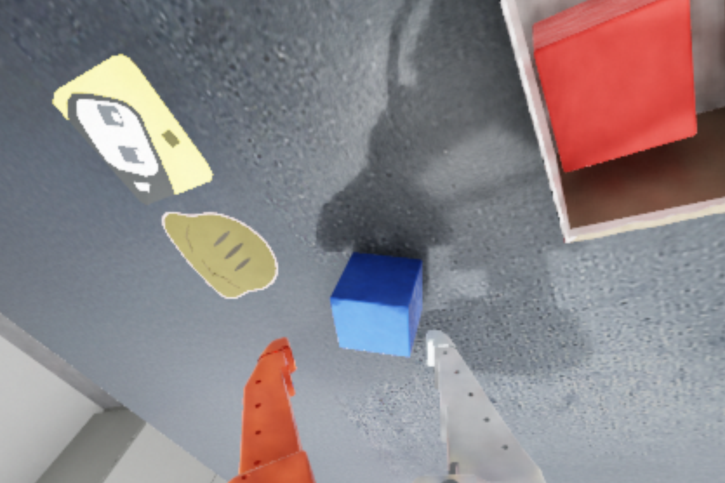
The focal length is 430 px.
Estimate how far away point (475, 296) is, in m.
0.184
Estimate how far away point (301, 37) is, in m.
0.128
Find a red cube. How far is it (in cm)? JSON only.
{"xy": [609, 79], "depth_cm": 9.3}
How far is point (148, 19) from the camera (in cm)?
13.2
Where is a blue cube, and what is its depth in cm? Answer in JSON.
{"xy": [378, 306], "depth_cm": 15.6}
